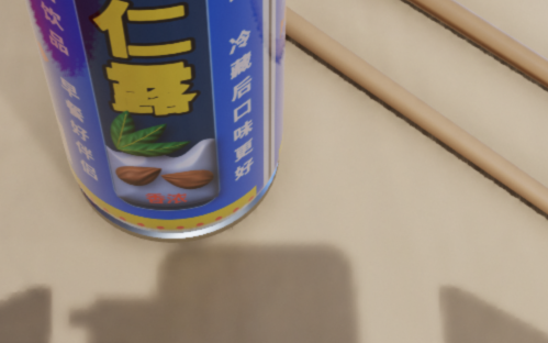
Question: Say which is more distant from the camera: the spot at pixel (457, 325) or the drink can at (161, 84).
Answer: The spot at pixel (457, 325)

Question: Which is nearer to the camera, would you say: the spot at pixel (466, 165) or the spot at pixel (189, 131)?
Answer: The spot at pixel (189, 131)

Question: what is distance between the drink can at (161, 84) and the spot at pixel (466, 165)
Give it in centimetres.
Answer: 9.6 cm

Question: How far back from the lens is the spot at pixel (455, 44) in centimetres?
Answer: 30.8 cm

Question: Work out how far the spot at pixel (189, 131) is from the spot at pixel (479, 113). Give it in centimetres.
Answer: 9.1 cm

